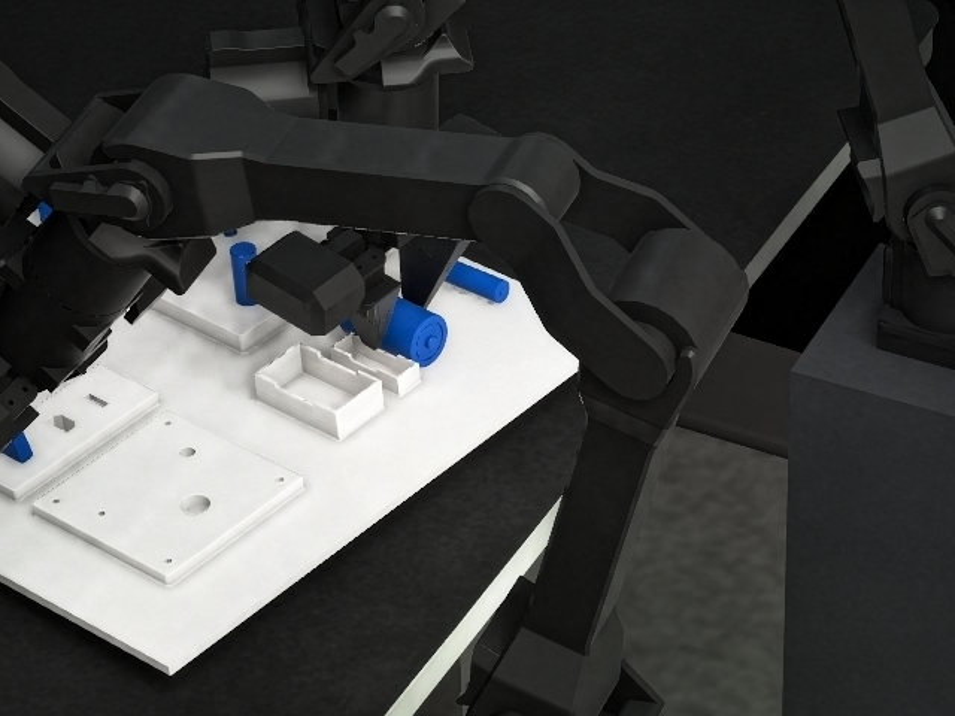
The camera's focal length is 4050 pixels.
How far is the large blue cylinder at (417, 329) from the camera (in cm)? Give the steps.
True size ≈ 3.1 cm
Edge pixels: (406, 357), (426, 309)
Size in the image = √((426 − 406)² + (357 − 309)²) = 52 px
Distance from the camera = focal length × true size / size in the image = 4050 × 3.1 / 52 = 241.4 cm
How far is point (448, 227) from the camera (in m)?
1.83
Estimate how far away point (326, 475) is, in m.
2.30
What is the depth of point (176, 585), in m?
2.23
